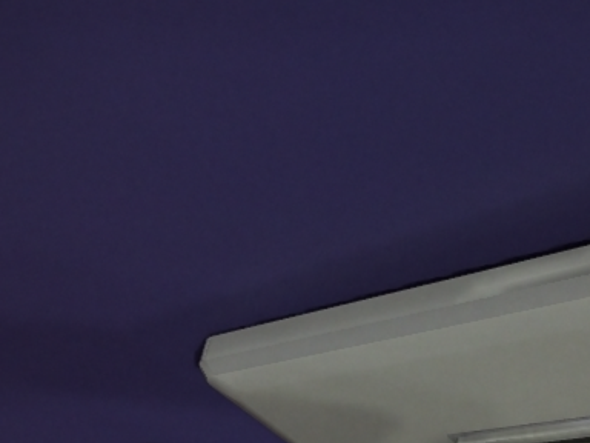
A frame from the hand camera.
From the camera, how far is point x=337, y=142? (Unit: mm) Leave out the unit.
99
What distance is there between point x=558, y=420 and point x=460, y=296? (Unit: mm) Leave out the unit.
23
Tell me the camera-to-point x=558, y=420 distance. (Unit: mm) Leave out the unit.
114
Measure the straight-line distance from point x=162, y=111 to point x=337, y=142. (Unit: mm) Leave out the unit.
19
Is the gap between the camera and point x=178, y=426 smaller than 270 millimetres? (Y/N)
Y.
